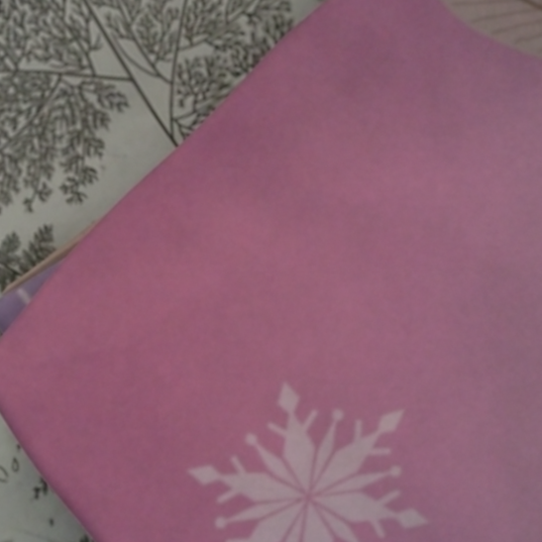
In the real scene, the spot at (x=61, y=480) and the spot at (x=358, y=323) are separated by 74mm, point to point.
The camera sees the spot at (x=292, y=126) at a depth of 554mm.
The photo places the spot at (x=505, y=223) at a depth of 553mm.
